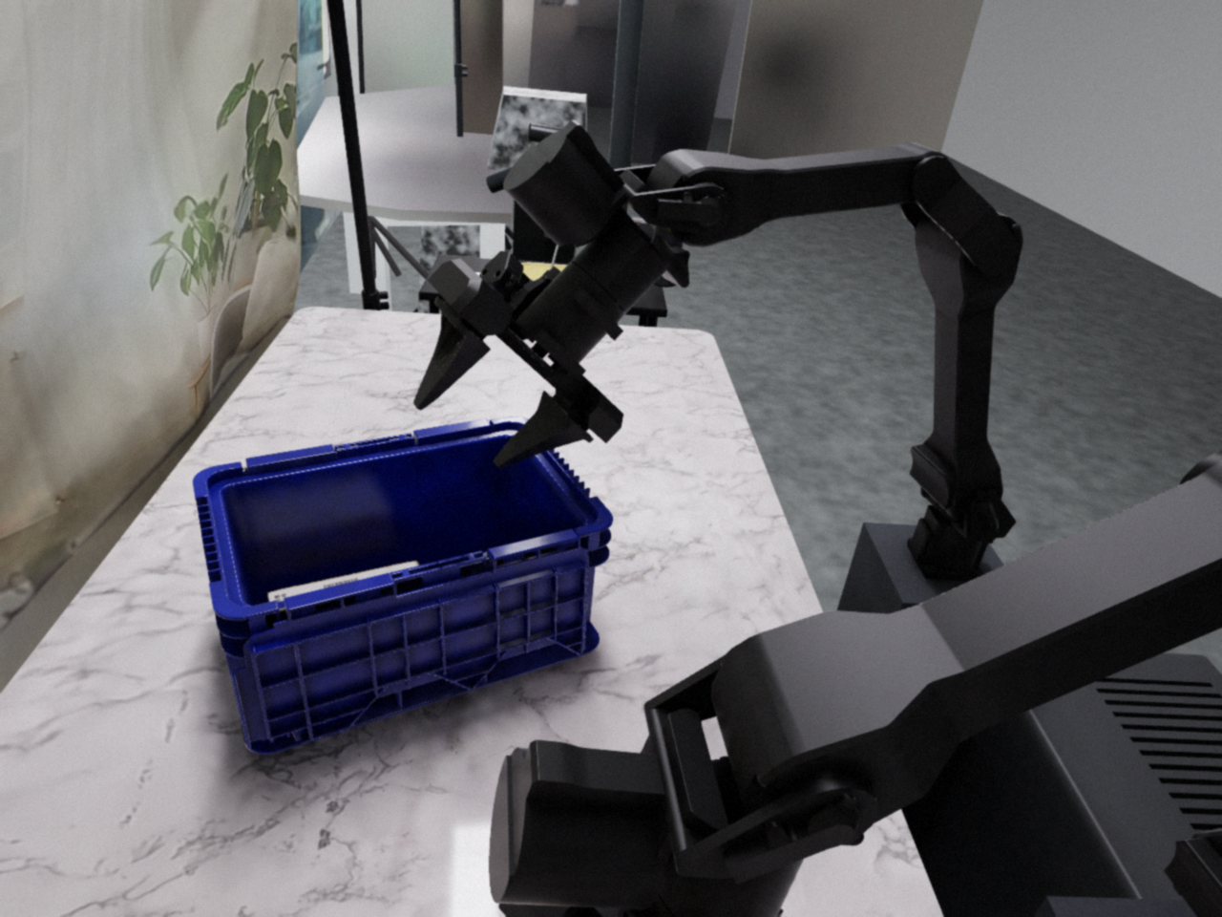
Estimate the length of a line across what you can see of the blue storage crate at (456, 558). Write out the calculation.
Physical size ≈ 29.0 cm
Opposite edges: (215, 616), (612, 522)
Apparent size = sqrt((612 - 215)^2 + (616 - 522)^2) = 408 px
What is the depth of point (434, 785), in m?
0.598
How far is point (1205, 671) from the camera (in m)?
0.905
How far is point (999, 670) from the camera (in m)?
0.282
